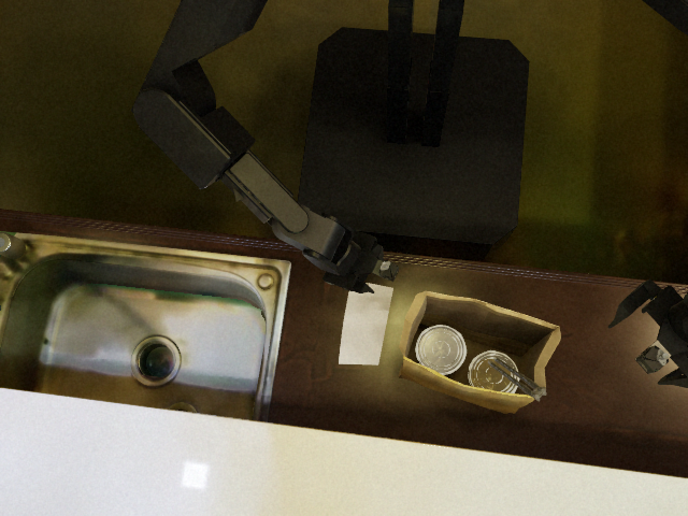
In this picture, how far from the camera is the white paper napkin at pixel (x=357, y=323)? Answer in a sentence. The white paper napkin at pixel (x=357, y=323) appears at a camera distance of 1.39 m.
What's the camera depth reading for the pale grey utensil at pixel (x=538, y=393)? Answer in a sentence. The range from the camera to the pale grey utensil at pixel (x=538, y=393) is 1.05 m.
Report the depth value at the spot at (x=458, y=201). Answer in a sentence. From the look of it, the spot at (x=458, y=201) is 1.98 m from the camera.
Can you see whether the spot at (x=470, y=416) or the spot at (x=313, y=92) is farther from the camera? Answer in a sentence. For the spot at (x=470, y=416) versus the spot at (x=313, y=92), the deeper object is the spot at (x=313, y=92).
